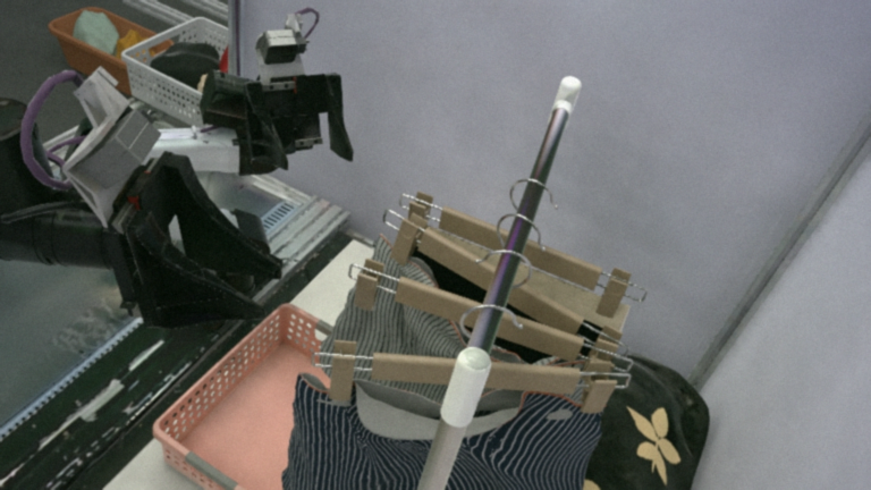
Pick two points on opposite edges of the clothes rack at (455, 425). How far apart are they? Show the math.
True span ≈ 2.5 cm
Edges: (445, 395), (477, 406)
Span in pixels = √((477 − 445)² + (406 − 395)²) = 34 px
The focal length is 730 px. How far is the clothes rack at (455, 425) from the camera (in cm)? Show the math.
Distance from the camera = focal length × true span ÷ span in pixels = 730 × 2.5 ÷ 34 = 53.7 cm
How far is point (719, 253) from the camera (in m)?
1.154
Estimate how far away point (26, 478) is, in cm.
97.9
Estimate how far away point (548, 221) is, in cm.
128.1
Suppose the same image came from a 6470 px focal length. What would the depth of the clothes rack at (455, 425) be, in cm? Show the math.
Distance from the camera = focal length × true span ÷ span in pixels = 6470 × 2.5 ÷ 34 = 475.7 cm
